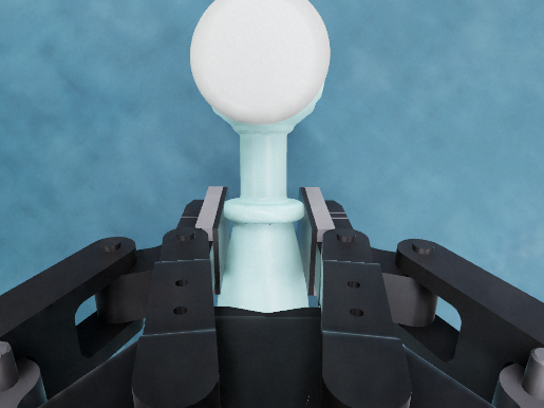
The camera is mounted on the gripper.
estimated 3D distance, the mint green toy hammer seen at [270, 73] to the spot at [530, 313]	74 mm
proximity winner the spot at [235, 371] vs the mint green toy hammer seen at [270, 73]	the spot at [235, 371]
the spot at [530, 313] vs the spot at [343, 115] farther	the spot at [343, 115]
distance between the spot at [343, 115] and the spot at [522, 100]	83 mm
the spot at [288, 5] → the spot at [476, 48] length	147 mm
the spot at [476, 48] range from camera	213 mm
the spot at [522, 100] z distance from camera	211 mm
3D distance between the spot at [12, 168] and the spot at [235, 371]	189 mm
